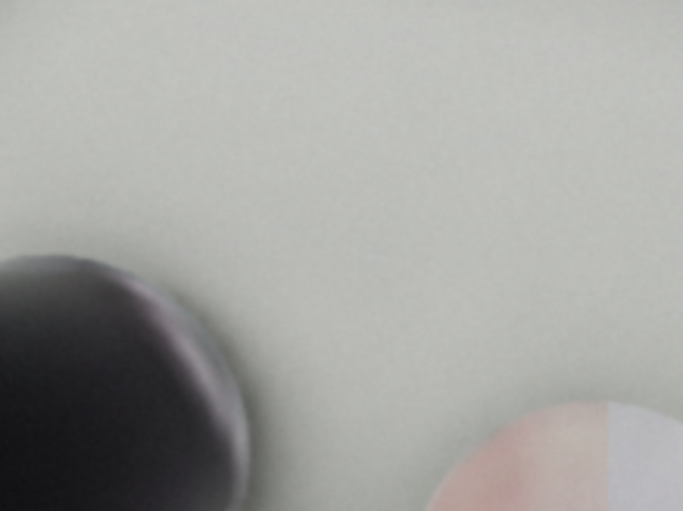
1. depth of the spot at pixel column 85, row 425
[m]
Approx. 0.156 m.
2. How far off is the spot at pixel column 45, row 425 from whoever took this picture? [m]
Approx. 0.149 m.
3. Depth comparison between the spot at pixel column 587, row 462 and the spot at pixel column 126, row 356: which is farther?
The spot at pixel column 126, row 356.
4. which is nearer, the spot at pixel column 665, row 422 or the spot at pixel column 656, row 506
The spot at pixel column 656, row 506.
